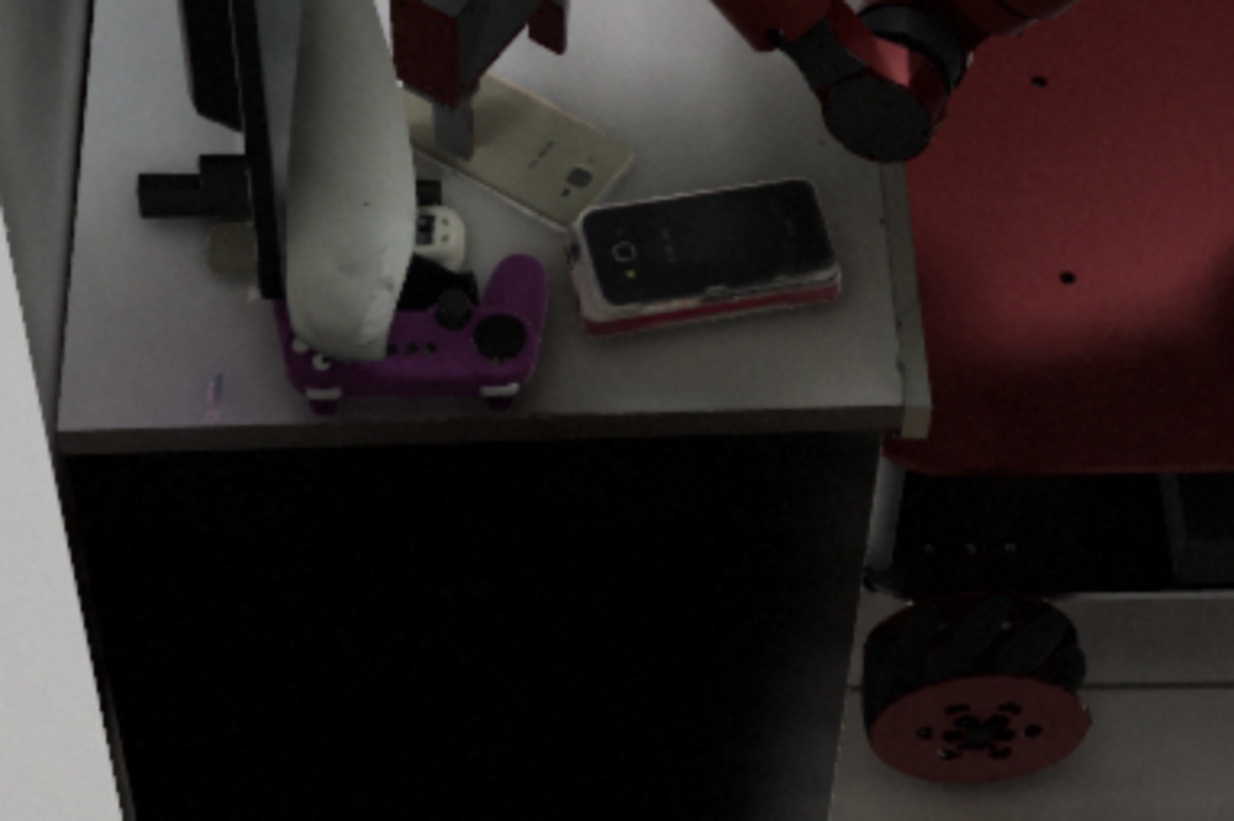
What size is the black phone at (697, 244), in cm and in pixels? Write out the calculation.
Real size ≈ 14.4 cm
Edges: (587, 261), (827, 225)
Apparent size = √((827 − 587)² + (261 − 225)²) = 243 px
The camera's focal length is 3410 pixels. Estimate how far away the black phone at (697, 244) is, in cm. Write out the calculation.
Distance = focal length × real size / apparent size = 3410 × 14.4 / 243 = 202.1 cm
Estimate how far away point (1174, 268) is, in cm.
262.5
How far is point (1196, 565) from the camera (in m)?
2.63
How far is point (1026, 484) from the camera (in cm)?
270.9
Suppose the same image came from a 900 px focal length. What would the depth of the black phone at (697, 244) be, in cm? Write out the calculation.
Distance = focal length × real size / apparent size = 900 × 14.4 / 243 = 53.3 cm
